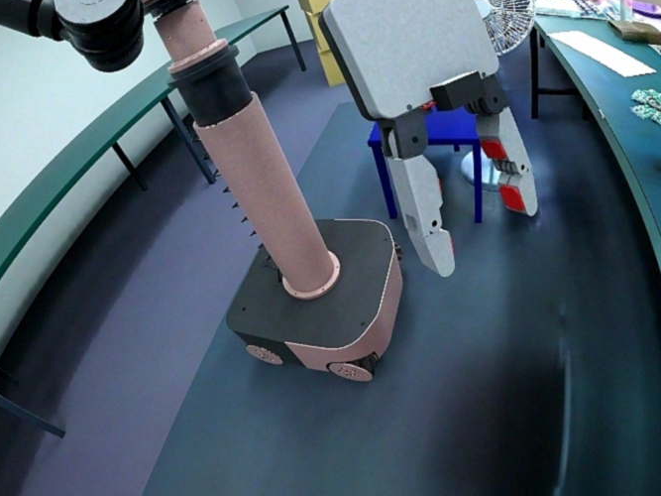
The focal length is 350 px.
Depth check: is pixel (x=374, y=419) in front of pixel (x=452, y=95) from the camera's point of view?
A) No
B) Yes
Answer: A
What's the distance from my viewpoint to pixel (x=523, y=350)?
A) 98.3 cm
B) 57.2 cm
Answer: A
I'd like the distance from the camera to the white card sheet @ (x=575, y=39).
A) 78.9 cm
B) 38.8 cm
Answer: A
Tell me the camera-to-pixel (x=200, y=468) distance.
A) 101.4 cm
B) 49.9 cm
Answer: A
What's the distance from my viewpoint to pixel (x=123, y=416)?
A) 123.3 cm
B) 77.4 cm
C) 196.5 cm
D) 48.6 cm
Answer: A
